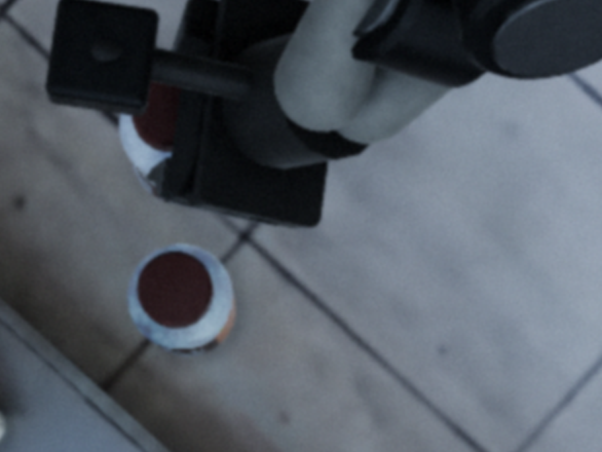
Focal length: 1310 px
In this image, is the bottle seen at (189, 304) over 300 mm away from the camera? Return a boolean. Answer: true
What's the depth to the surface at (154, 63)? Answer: 536 mm
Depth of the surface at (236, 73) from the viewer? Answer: 551 mm
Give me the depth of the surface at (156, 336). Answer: 663 mm
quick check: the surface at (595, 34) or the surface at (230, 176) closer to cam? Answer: the surface at (595, 34)
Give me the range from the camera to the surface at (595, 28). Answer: 448 mm
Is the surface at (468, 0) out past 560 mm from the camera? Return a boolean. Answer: false
